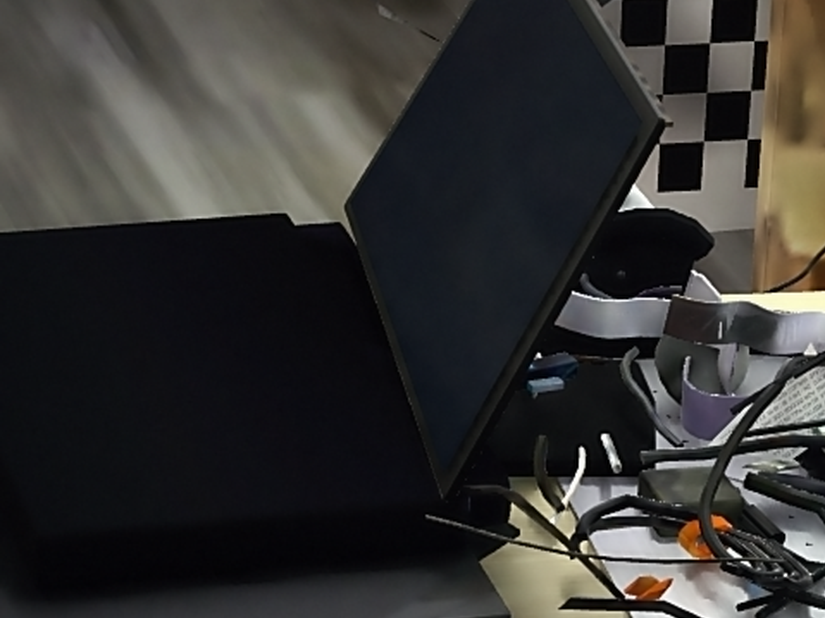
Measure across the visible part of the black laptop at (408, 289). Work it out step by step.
Physical size ≈ 43.5 cm
Edges: (5, 521), (652, 150)
Apparent size = sqrt((652 - 5)^2 + (521 - 150)^2) = 746 px
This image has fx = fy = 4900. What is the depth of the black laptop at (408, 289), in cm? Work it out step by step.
Depth = focal length * physical size / apparent size = 4900 * 43.5 / 746 = 285.7 cm
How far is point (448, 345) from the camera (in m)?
2.983
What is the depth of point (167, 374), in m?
3.033
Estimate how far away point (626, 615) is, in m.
3.033
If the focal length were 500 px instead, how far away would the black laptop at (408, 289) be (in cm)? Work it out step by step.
Depth = focal length * physical size / apparent size = 500 * 43.5 / 746 = 29.2 cm
